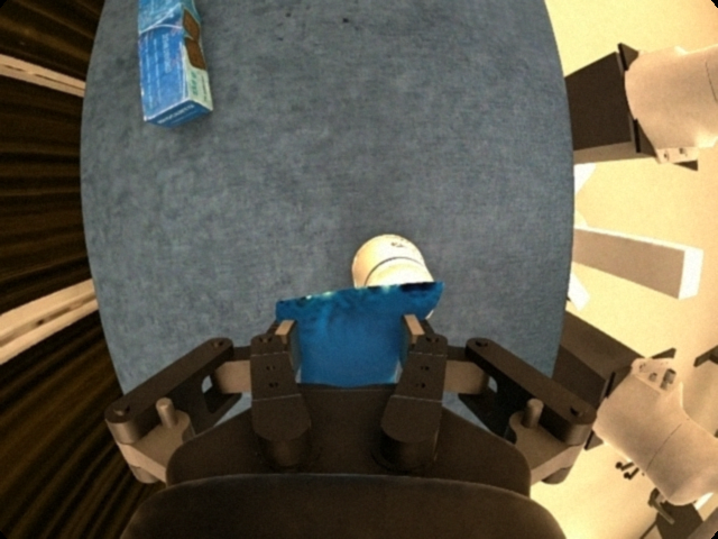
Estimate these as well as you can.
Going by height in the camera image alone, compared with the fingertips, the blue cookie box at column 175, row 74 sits higher.
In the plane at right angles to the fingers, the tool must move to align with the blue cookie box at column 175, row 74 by 6.6 inches to the left and 7.6 inches up.
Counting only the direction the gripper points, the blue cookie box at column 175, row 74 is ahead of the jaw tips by 4.1 inches.
